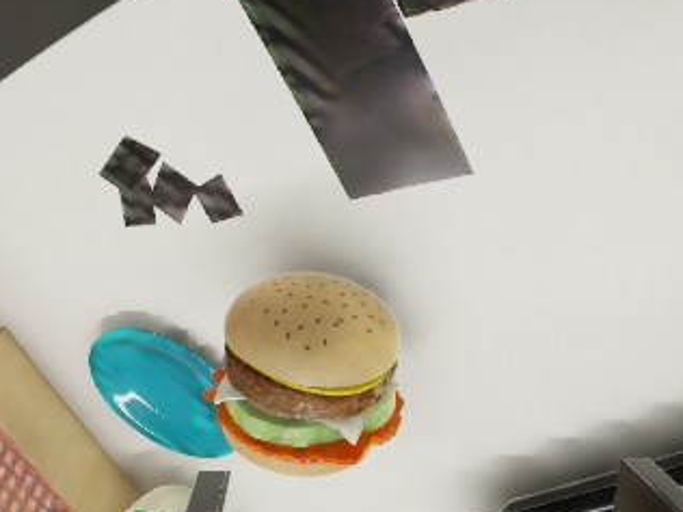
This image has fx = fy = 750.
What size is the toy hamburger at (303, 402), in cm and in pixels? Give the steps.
Physical size ~ 7.8 cm
Opposite edges: (303, 272), (303, 477)
Size in the image = 477 - 272 = 205 px
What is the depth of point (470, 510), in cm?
38.8
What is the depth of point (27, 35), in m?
1.27
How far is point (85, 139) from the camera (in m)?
0.31
